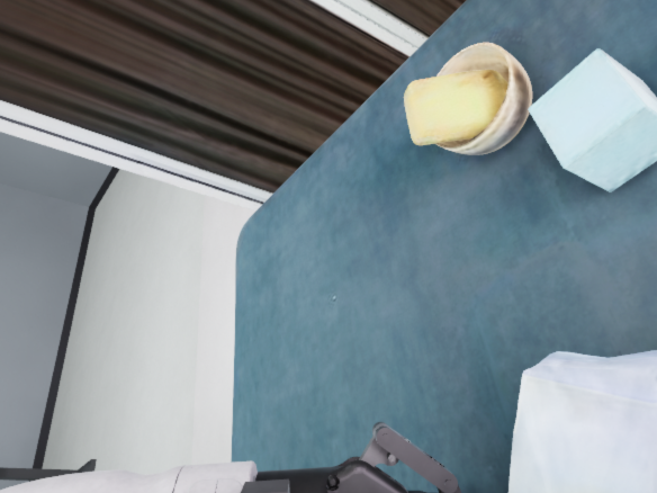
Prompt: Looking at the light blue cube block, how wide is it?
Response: ~3.8 inches

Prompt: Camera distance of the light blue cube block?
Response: ~15.6 inches

